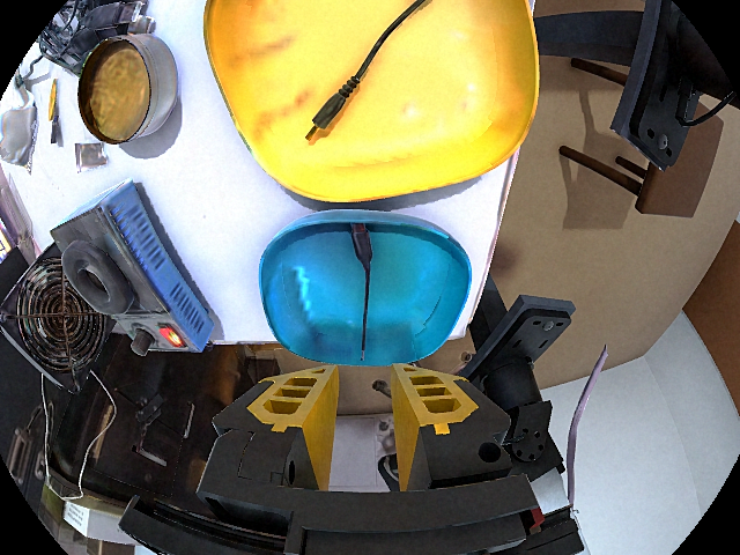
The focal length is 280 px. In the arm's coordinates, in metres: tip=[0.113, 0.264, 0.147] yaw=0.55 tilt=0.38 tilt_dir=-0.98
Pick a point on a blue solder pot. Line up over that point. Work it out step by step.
Blue solder pot: pixel (110, 278)
Going straight down, the gripper lands at: (364, 262)
Offset right in the image ≈ -0.170 m
Offset up in the image ≈ 0.031 m, after correcting for the viewing angle (in raw pixels, the point is below the landing spot)
Image right, in the arm's axes = (cos(yaw), sin(yaw)) = (cos(0.55), sin(0.55)) = (0.853, 0.523)
Image up, in the arm's axes = (-sin(yaw), cos(yaw)) = (-0.523, 0.853)
Move = offset right * image right + offset up * image up = -0.170 * (0.853, 0.523) + 0.031 * (-0.523, 0.853) = (-0.161, -0.062) m
New position = tip + move = (0.113, 0.264) + (-0.161, -0.062) = (-0.048, 0.202) m
Length of the move = sqrt((-0.161)^2 + (-0.062)^2) = 0.173 m
Lined up before the move (within 0.02 m)? 0.173 >= 0.02, so no
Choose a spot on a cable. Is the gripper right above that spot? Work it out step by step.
Cable: pixel (360, 231)
Going straight down, the gripper lands at: (364, 262)
Offset right in the image ≈ -0.002 m
Offset up in the image ≈ 0.025 m
Image right, in the arm's axes = (cos(yaw), sin(yaw)) = (cos(0.55), sin(0.55)) = (0.853, 0.523)
Image up, in the arm's axes = (-sin(yaw), cos(yaw)) = (-0.523, 0.853)
Move = offset right * image right + offset up * image up = -0.002 * (0.853, 0.523) + 0.025 * (-0.523, 0.853) = (-0.015, 0.020) m
New position = tip + move = (0.113, 0.264) + (-0.015, 0.020) = (0.098, 0.284) m
Length of the move = sqrt((-0.015)^2 + 0.020^2) = 0.025 m
Lined up (within 0.02 m)? 0.025 >= 0.02, so no
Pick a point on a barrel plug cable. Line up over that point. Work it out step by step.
Barrel plug cable: pixel (339, 101)
Going straight down, the gripper lands at: (364, 262)
Offset right in the image ≈ -0.011 m
Offset up in the image ≈ 0.104 m
Image right, in the arm's axes = (cos(yaw), sin(yaw)) = (cos(0.55), sin(0.55)) = (0.853, 0.523)
Image up, in the arm's axes = (-sin(yaw), cos(yaw)) = (-0.523, 0.853)
Move = offset right * image right + offset up * image up = -0.011 * (0.853, 0.523) + 0.104 * (-0.523, 0.853) = (-0.064, 0.083) m
New position = tip + move = (0.113, 0.264) + (-0.064, 0.083) = (0.049, 0.347) m
Length of the move = sqrt((-0.064)^2 + 0.083^2) = 0.105 m
Lined up before the move (within 0.02 m)? 0.105 >= 0.02, so no
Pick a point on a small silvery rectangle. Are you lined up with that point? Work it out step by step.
Small silvery rectangle: pixel (87, 153)
Going straight down, the gripper lands at: (364, 262)
Offset right in the image ≈ -0.209 m
Offset up in the image ≈ 0.109 m
Image right, in the arm's axes = (cos(yaw), sin(yaw)) = (cos(0.55), sin(0.55)) = (0.853, 0.523)
Image up, in the arm's axes = (-sin(yaw), cos(yaw)) = (-0.523, 0.853)
Move = offset right * image right + offset up * image up = -0.209 * (0.853, 0.523) + 0.109 * (-0.523, 0.853) = (-0.235, -0.016) m
New position = tip + move = (0.113, 0.264) + (-0.235, -0.016) = (-0.122, 0.248) m
Length of the move = sqrt((-0.235)^2 + (-0.016)^2) = 0.236 m
Lined up (within 0.02 m)? 0.236 >= 0.02, so no
